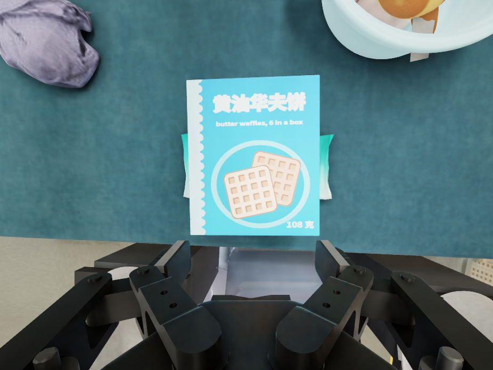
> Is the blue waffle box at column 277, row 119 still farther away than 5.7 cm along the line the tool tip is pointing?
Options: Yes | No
Yes
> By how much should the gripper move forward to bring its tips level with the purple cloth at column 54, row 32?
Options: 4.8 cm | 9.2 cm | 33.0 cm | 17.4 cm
17.4 cm
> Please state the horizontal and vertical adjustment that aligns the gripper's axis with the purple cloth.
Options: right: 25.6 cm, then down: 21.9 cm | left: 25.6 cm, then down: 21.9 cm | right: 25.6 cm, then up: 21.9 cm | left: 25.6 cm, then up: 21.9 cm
left: 25.6 cm, then up: 21.9 cm
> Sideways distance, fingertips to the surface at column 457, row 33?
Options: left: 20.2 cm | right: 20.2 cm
right: 20.2 cm
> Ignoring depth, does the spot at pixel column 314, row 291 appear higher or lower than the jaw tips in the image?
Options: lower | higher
lower
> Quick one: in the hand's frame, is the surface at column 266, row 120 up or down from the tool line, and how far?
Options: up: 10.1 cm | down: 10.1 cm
up: 10.1 cm
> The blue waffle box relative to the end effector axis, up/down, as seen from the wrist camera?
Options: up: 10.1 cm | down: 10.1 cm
up: 10.1 cm
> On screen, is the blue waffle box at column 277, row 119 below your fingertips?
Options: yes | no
no
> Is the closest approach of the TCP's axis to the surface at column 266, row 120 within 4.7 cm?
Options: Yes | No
No
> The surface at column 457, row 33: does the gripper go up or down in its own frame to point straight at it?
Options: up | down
up
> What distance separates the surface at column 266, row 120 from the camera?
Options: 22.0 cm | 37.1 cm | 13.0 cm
22.0 cm
